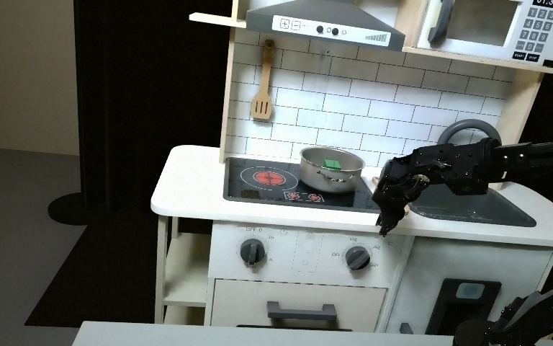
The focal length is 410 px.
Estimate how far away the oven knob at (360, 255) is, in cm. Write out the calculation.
True span: about 3.9 cm
Edge pixels: (347, 263), (368, 252)
Apparent span = sqrt((368 - 347)^2 + (263 - 252)^2) = 24 px
Depth = focal length * true span / apparent span = 410 * 3.9 / 24 = 66.6 cm
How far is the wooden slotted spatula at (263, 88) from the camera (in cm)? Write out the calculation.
True span: about 15.2 cm
Edge pixels: (260, 118), (270, 39)
Apparent span = sqrt((270 - 260)^2 + (118 - 39)^2) = 80 px
Depth = focal length * true span / apparent span = 410 * 15.2 / 80 = 77.9 cm
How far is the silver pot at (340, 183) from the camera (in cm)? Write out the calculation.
True span: about 10.9 cm
Edge pixels: (300, 165), (360, 175)
Apparent span = sqrt((360 - 300)^2 + (175 - 165)^2) = 61 px
Depth = focal length * true span / apparent span = 410 * 10.9 / 61 = 73.3 cm
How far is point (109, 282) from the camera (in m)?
1.264
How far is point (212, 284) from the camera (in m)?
0.689
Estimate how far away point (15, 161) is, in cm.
196.0
